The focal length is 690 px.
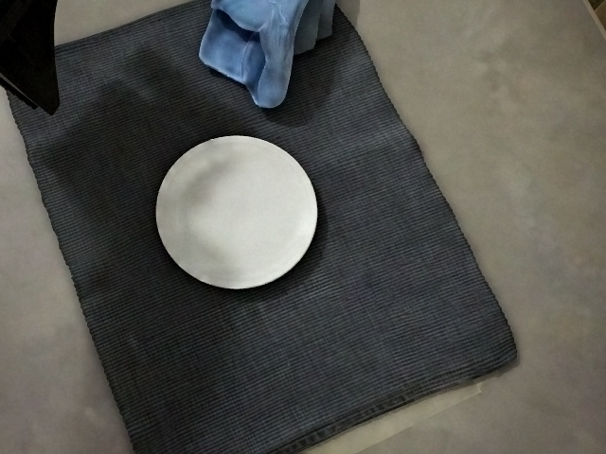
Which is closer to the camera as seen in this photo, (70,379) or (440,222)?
(70,379)

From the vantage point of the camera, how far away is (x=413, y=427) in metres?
0.58

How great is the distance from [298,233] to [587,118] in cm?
30.9

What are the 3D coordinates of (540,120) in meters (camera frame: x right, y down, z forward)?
(0.228, -0.103, 0.673)

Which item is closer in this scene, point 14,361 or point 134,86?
point 14,361

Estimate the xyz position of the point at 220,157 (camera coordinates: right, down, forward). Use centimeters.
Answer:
(-7.4, -6.2, 61.7)

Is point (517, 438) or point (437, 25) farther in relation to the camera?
point (437, 25)

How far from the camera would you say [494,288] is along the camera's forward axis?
619 mm

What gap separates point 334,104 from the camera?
2.146 feet

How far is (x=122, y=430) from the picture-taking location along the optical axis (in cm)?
55.4

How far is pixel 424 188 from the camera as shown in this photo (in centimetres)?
63.7

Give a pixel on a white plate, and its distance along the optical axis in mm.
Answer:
[240, 235], 598 mm

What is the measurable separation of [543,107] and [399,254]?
0.697 feet

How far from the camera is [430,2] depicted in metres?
0.70

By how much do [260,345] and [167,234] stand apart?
12.4 centimetres

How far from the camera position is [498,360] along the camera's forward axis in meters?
0.59

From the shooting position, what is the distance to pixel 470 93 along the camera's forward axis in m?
0.68

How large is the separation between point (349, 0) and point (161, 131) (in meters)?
0.23
